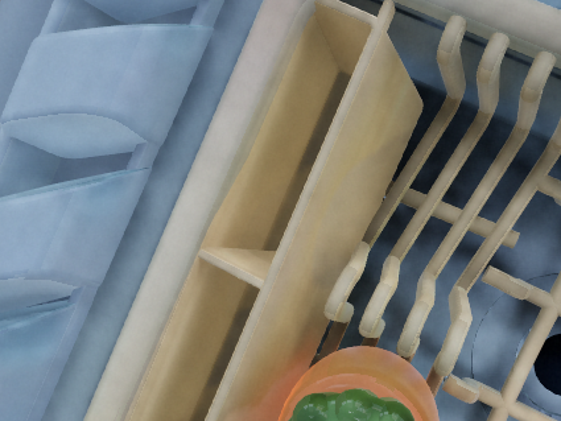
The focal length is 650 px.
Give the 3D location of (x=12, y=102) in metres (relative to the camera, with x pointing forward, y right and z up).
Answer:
(0.121, -0.048, 0.019)

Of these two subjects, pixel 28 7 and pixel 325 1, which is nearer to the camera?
pixel 325 1

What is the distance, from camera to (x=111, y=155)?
0.450 feet

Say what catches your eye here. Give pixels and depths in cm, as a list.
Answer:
- yellow dish rack (328, 170): 12.4 cm

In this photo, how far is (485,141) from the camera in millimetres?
171

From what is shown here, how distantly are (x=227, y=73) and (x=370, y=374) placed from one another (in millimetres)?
68

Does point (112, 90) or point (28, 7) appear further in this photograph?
point (28, 7)

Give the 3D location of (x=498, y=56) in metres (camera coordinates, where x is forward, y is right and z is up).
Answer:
(0.114, 0.039, 0.028)

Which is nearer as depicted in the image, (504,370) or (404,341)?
(404,341)

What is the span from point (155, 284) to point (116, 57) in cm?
4.2

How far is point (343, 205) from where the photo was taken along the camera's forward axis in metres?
0.138

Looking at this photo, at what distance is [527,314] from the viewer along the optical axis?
6.67 inches

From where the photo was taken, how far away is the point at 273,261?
12.4 cm

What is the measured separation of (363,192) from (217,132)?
38 millimetres

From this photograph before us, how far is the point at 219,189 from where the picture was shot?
125 mm

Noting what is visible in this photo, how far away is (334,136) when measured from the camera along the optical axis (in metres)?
0.121

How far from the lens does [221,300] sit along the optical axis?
0.499 ft

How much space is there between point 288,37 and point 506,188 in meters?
0.080
